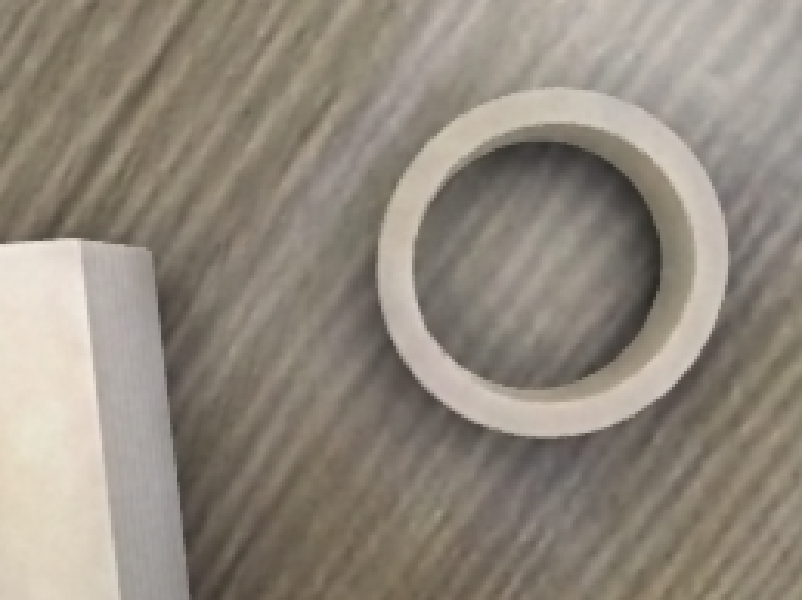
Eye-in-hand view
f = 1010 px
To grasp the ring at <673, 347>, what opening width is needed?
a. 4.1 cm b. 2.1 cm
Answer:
a
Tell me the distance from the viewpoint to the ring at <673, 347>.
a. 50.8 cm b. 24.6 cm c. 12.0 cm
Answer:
c
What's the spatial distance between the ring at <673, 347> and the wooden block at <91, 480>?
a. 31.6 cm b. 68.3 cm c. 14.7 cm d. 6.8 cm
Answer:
d
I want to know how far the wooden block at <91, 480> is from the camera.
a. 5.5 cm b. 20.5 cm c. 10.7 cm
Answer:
c
